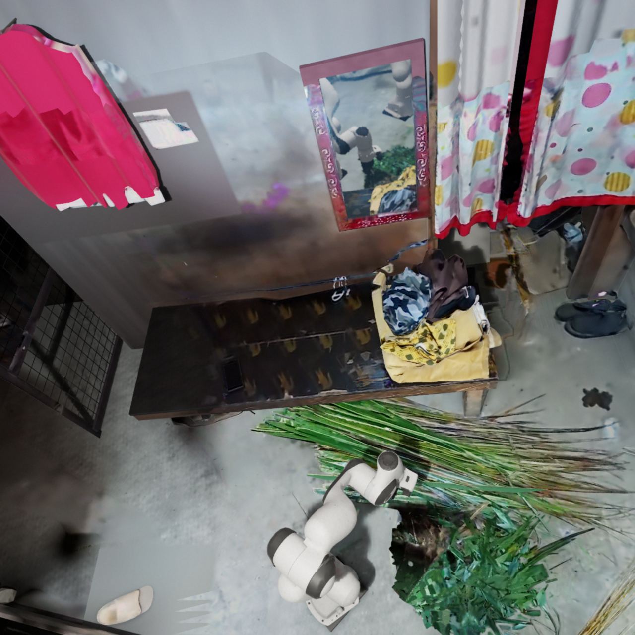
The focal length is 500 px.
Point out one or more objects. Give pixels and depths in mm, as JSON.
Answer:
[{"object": "cream slipper", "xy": [116, 609], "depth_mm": 2081}, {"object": "yellow patterned cloth", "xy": [421, 347], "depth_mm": 1898}]

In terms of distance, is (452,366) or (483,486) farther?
(483,486)

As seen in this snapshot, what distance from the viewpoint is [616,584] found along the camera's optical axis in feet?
5.982

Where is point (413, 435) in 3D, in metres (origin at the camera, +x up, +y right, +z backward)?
(-0.529, 0.429, -2.253)

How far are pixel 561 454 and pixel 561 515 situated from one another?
0.250 meters

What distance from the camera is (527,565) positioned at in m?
1.909

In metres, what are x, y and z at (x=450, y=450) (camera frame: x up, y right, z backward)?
(-0.580, 0.578, -2.193)

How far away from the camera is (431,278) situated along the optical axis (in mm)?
1956

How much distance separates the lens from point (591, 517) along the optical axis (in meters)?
1.959

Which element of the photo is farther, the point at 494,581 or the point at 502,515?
the point at 502,515

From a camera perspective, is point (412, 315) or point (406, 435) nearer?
point (412, 315)

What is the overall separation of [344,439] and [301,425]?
8.62 inches

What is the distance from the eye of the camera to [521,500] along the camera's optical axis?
203.5cm

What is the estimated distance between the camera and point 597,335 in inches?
92.99

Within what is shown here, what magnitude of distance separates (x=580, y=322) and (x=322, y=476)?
1.425 m

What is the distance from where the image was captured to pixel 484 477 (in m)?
2.084

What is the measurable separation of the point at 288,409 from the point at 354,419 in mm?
320

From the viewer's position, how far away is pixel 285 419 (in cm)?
239.5
